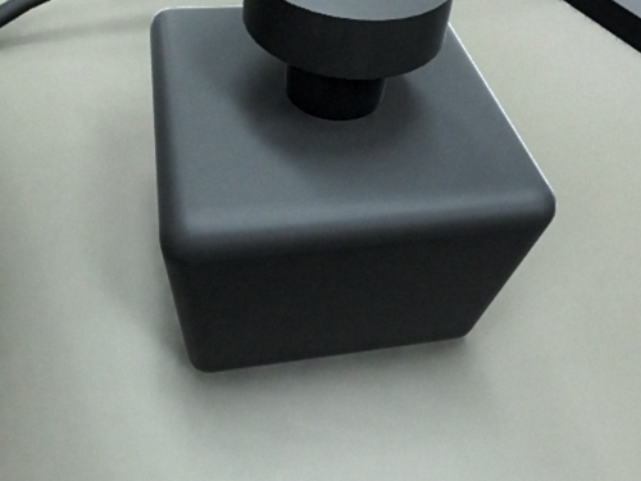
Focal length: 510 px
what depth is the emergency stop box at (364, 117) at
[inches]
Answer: Somewhere near 4.4 inches.
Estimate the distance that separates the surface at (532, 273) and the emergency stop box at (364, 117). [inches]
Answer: Looks like 3.4 inches.
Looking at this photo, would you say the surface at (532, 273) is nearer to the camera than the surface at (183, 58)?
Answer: no
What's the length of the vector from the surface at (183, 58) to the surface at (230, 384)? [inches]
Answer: It comes to 3.2 inches.
